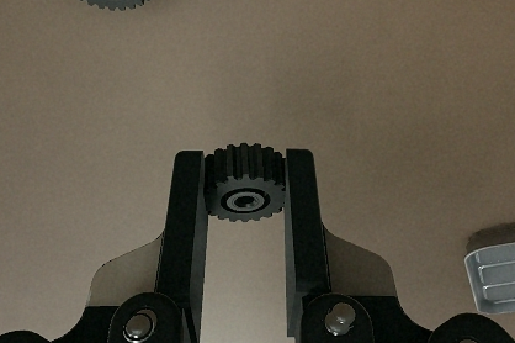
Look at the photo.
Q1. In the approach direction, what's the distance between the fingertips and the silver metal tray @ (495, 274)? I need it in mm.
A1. 119 mm

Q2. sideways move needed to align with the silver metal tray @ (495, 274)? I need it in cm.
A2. right 18.3 cm

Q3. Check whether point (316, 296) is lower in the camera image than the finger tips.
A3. yes

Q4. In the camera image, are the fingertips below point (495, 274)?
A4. no

